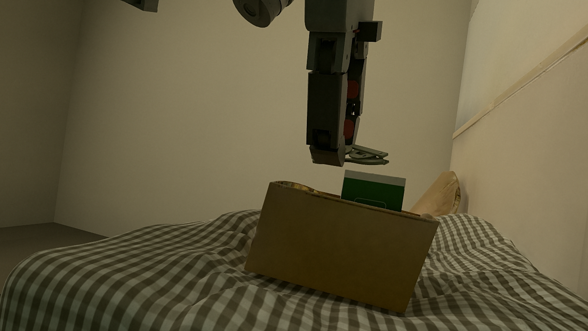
Query: Give me the range from the camera to the point at x=353, y=252. (Unit: cm) No need to be exact.
Result: 35
Query: In this picture, how far from the camera is the point at x=37, y=273? (Unit: cm) No need to be exact.
Result: 32
Query: Camera-to-brown open cardboard box located at x=393, y=258 range? (Unit: cm) No need to be exact.
Result: 34
Query: Which has the larger depth value, the point at x=401, y=17 or the point at x=546, y=312?
Result: point at x=401, y=17
Query: What depth does the camera see the point at x=340, y=185 at? (Unit: cm) No need to be exact.
Result: 225
Query: Need depth of the point at x=493, y=266 from the camera. (Unit: cm) No need to be exact.
Result: 60
Query: Give me the range from the camera to the point at x=328, y=46. (Unit: cm) No need to be exact.
Result: 38
